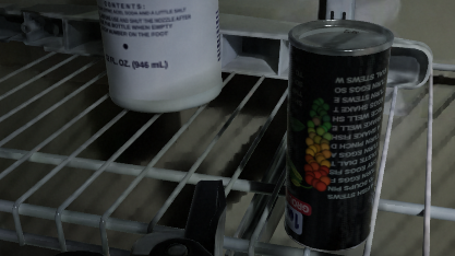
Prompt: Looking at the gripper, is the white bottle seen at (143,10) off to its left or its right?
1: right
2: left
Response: 2

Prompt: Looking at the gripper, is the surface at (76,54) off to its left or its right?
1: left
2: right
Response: 1

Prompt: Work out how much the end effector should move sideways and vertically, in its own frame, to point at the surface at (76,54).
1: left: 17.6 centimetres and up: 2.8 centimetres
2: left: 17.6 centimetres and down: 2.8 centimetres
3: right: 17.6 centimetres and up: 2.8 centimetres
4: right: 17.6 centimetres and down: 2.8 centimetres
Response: 2

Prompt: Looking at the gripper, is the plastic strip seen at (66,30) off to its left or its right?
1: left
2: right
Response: 1

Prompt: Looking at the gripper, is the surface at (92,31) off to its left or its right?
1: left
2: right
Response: 1

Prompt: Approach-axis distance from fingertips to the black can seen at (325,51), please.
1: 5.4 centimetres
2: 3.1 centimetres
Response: 1

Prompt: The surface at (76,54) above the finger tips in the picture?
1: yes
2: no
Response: 1

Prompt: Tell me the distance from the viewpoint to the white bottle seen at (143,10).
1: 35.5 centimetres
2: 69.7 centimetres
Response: 1

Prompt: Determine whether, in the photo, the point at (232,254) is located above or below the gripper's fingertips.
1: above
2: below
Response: 2

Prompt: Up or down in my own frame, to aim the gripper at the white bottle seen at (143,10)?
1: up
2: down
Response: 1

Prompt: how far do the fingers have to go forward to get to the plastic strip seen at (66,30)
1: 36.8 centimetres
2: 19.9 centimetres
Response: 1

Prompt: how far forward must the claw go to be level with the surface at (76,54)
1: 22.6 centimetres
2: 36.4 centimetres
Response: 2

